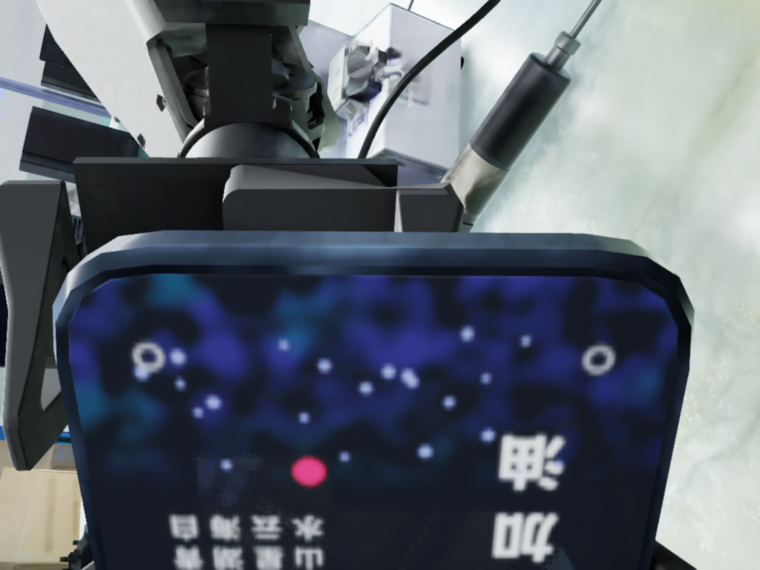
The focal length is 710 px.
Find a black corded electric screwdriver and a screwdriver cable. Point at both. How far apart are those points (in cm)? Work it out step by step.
Black corded electric screwdriver: at (512, 113), depth ≈ 44.8 cm
Screwdriver cable: at (394, 96), depth ≈ 48.2 cm
Difference in the image plane ≈ 7.6 cm
Depth difference = 48.2 − 44.8 = 3.4 cm
Distance = √(difference in the image plane² + depth difference²) = √(7.6² + 3.4²) = 8.3 cm
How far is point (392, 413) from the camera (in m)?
0.085
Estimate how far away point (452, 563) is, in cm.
9.4
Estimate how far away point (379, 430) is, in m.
0.086
